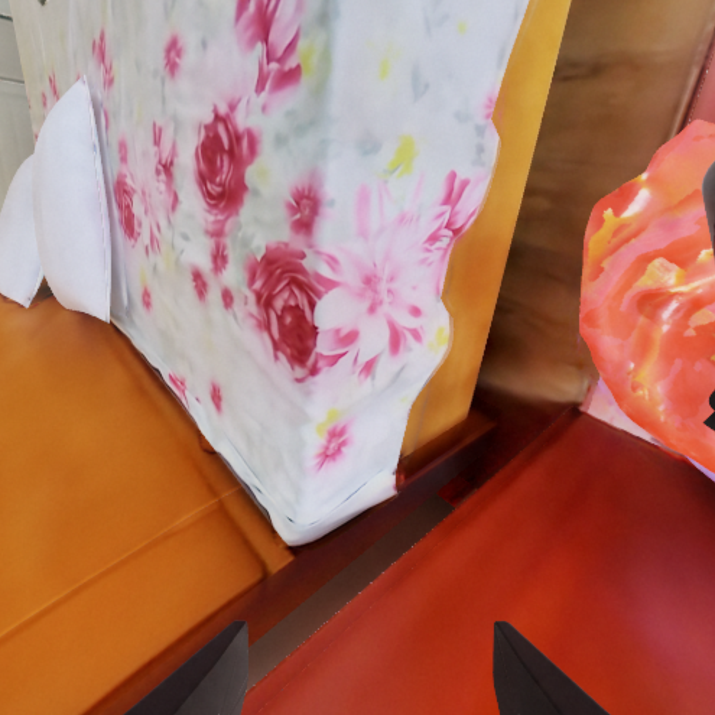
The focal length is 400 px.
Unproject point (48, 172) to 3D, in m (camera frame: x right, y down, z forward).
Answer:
(-0.614, -0.394, 0.787)

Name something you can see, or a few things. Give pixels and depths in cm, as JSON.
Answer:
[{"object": "white pillow", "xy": [74, 278], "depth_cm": 81.3}]

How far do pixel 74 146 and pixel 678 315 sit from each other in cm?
98.4

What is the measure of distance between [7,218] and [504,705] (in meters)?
1.51

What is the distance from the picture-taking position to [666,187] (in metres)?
0.28

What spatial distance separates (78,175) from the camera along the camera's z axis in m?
0.74

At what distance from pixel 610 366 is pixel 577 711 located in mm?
360

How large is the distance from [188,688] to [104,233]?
0.90 metres

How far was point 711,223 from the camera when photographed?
11.8cm

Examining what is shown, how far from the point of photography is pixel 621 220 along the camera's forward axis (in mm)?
302

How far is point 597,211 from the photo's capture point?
328 millimetres

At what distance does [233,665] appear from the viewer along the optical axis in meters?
0.09

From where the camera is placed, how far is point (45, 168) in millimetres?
796

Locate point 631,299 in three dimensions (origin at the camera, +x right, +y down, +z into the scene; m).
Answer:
(0.257, -0.063, 0.350)

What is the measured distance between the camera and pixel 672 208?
0.28 m
